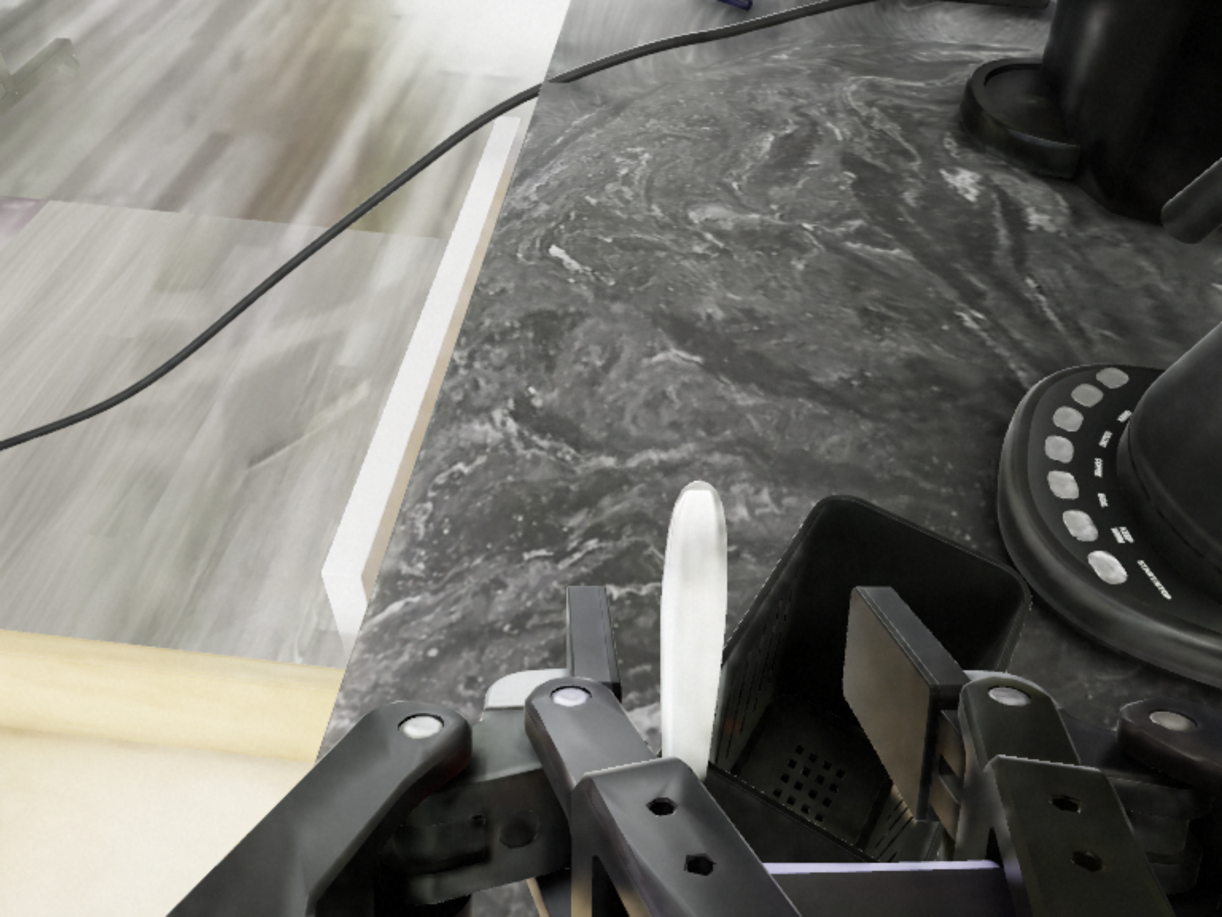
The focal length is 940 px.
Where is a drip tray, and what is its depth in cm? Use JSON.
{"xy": [1015, 96], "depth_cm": 64.4}
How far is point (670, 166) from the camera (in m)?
0.596
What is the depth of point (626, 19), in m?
0.746
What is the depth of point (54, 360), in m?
1.702
